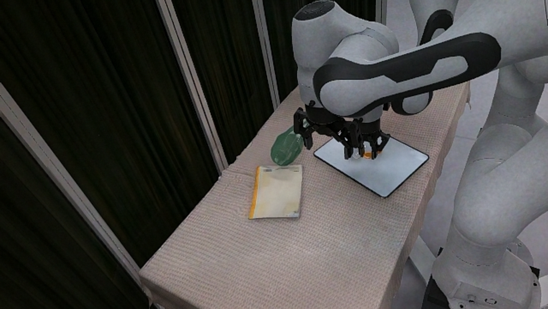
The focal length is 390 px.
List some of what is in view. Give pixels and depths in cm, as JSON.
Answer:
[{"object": "pale yellow paper book", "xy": [275, 191], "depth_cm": 122.6}]

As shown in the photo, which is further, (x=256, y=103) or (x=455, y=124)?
(x=256, y=103)

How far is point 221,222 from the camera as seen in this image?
118.1 centimetres

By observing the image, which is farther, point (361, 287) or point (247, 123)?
point (247, 123)

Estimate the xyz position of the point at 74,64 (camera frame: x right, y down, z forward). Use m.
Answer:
(-0.492, -0.220, 0.968)

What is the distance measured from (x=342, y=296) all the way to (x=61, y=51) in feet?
2.911

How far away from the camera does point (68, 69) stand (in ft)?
3.136

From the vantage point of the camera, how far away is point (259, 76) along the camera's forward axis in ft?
6.206

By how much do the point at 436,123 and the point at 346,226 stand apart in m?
0.525

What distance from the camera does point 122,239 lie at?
123.6cm

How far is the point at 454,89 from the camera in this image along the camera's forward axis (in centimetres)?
145.6

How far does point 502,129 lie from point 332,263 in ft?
1.709

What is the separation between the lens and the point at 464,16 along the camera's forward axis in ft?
1.628

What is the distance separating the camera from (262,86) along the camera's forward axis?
6.342 feet

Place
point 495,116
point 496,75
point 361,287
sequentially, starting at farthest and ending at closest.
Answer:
point 496,75
point 495,116
point 361,287

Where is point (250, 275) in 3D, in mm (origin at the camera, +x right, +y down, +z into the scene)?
(-62, 317, 1039)

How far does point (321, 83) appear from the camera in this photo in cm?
58.9

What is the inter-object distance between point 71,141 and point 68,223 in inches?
8.12
